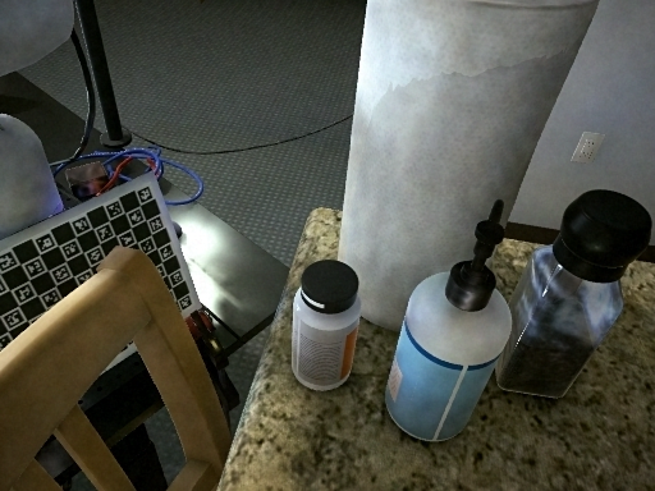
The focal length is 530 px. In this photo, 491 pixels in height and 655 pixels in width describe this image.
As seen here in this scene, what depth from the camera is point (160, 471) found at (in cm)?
90.2

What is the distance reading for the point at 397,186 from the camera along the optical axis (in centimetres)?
37.3

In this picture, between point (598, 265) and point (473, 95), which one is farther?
point (598, 265)

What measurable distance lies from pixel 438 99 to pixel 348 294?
138mm

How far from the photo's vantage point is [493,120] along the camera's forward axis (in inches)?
12.69

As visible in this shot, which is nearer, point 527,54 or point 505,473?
point 527,54

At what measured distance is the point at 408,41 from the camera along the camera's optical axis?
307mm

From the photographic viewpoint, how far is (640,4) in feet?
4.712

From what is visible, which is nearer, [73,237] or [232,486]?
[232,486]

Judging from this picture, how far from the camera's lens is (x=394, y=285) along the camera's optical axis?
43.4cm

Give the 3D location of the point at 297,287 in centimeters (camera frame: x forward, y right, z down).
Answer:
(50.1, -2.8, 3.9)

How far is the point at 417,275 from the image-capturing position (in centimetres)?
41.9

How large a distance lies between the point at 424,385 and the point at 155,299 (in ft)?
0.755

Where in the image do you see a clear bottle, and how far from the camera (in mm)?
(541,342), 383 mm

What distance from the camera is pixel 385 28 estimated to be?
317 millimetres

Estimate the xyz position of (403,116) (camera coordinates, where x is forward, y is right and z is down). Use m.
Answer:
(0.337, 0.048, -0.082)

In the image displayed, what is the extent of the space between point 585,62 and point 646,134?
33.4cm

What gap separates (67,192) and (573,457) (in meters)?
0.846
